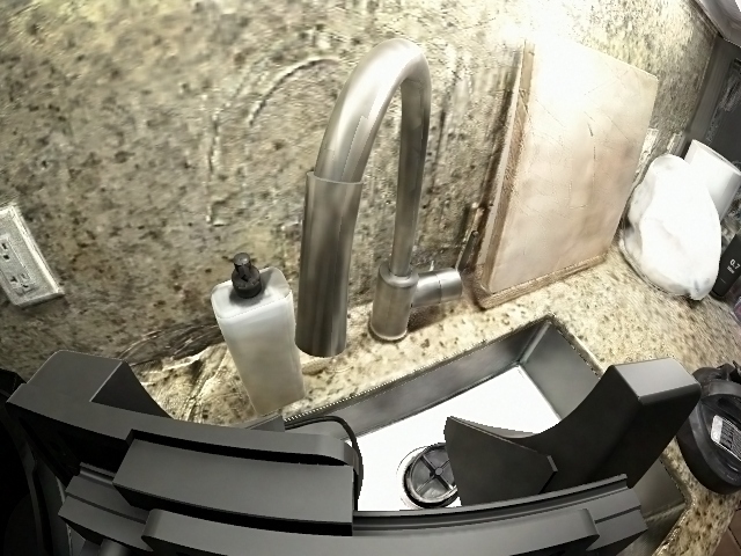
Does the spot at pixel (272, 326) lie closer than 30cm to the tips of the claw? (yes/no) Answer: yes
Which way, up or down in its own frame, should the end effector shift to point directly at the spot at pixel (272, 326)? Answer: down
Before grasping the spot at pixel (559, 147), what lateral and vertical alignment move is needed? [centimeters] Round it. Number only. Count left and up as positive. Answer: [-26, +10]
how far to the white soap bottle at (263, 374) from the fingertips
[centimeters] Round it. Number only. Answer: 19
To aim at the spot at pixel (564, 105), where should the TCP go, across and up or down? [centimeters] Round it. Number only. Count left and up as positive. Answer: [-25, +15]
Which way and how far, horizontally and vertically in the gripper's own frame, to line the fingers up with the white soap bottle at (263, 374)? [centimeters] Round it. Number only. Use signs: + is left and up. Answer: [+10, -10]
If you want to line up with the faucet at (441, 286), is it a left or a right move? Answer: right
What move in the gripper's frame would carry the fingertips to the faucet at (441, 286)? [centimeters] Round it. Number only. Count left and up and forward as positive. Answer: [-9, -8, +27]
